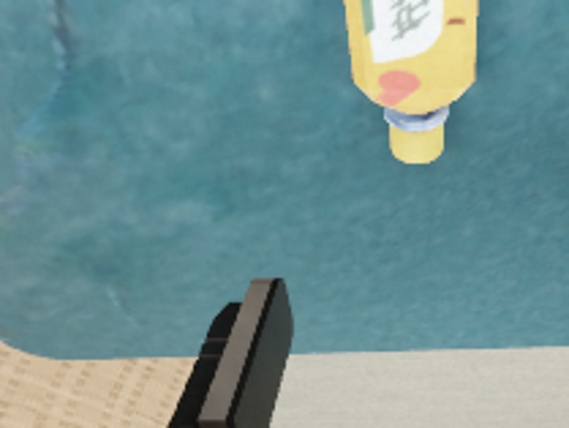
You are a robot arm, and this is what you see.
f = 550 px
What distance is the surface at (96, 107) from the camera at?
35.6 centimetres.
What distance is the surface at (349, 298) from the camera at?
44.8 centimetres.
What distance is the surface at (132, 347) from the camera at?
54.1 centimetres.
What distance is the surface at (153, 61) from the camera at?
32.4 centimetres.
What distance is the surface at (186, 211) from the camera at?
40.6 centimetres.
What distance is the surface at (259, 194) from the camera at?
38.3 centimetres.
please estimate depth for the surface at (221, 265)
44.3 centimetres.
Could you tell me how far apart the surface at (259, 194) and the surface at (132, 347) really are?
22.5 centimetres.
